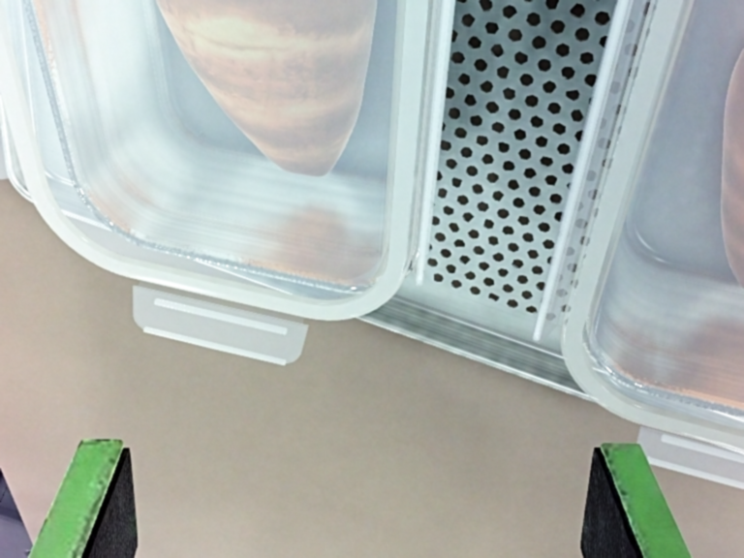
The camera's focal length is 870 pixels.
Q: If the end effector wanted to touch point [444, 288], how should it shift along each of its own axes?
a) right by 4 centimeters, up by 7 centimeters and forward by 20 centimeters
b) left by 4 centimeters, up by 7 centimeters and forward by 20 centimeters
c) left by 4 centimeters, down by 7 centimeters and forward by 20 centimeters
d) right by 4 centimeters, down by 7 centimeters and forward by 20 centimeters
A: d) right by 4 centimeters, down by 7 centimeters and forward by 20 centimeters
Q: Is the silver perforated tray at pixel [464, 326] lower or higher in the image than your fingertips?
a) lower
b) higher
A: b) higher
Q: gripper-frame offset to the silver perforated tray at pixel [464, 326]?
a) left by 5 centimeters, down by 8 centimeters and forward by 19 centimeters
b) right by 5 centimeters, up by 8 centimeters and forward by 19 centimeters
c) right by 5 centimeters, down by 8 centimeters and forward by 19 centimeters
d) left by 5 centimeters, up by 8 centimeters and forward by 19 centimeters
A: c) right by 5 centimeters, down by 8 centimeters and forward by 19 centimeters
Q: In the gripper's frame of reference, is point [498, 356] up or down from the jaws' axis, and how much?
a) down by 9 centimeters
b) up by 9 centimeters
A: a) down by 9 centimeters
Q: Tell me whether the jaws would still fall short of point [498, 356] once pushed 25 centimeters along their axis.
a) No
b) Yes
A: a) No
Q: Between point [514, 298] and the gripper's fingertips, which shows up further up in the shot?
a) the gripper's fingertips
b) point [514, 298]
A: b) point [514, 298]
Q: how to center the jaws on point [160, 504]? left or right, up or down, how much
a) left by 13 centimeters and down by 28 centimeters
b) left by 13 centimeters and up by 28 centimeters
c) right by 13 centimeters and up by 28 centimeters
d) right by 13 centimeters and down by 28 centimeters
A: a) left by 13 centimeters and down by 28 centimeters
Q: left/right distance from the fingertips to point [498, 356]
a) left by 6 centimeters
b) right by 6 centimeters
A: b) right by 6 centimeters
